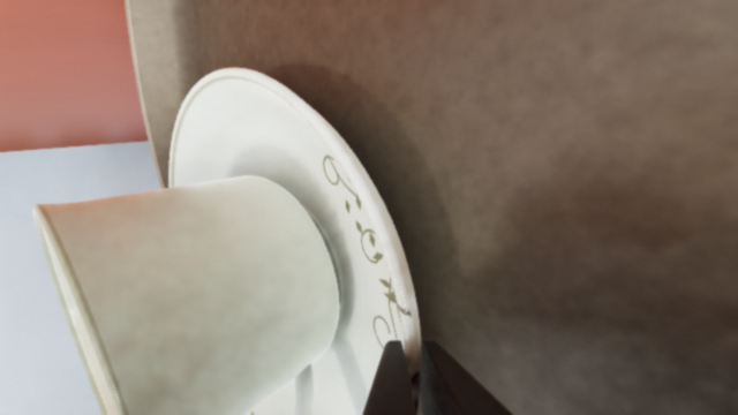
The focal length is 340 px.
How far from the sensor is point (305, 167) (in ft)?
0.34

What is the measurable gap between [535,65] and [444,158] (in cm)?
2.6

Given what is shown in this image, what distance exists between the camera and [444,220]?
84mm

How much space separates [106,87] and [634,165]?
1.073 ft

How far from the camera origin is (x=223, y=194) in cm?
9.1

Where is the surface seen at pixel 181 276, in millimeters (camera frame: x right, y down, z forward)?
(-39, 14, 70)

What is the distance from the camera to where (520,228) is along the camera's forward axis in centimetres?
7.1

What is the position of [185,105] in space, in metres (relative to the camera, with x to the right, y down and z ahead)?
(-0.063, -0.035, 0.116)

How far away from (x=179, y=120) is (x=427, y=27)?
0.312 ft

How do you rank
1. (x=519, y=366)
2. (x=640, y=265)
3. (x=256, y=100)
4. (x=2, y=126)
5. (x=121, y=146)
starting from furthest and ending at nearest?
(x=121, y=146) > (x=2, y=126) > (x=256, y=100) > (x=519, y=366) > (x=640, y=265)

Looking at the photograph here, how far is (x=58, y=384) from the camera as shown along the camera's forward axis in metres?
0.27

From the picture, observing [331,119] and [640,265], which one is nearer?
[640,265]

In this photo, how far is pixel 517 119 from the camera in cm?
6.7

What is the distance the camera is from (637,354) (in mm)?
62

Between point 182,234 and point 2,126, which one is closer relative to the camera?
point 182,234

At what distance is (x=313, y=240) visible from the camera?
9.4 centimetres

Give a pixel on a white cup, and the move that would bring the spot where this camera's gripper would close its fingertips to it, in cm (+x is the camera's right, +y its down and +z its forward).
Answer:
(228, 312), offset (-4.0, -1.4, -0.6)
